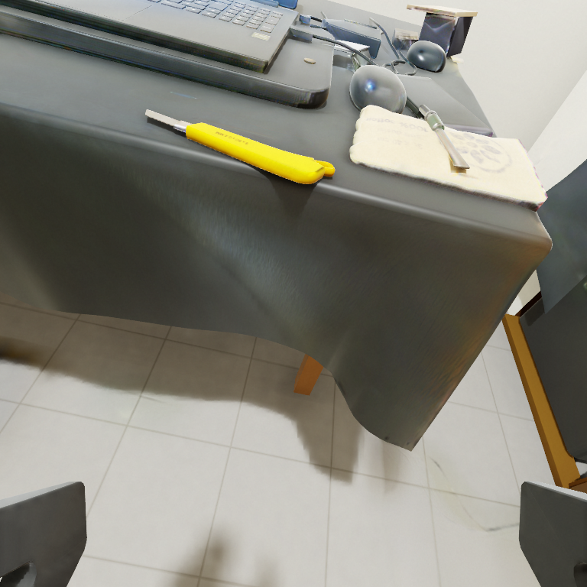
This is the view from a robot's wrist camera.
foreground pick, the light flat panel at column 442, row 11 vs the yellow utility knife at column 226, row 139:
yellow utility knife
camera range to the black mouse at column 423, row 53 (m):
0.544
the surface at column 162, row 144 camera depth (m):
0.287
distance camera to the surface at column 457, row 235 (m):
0.307
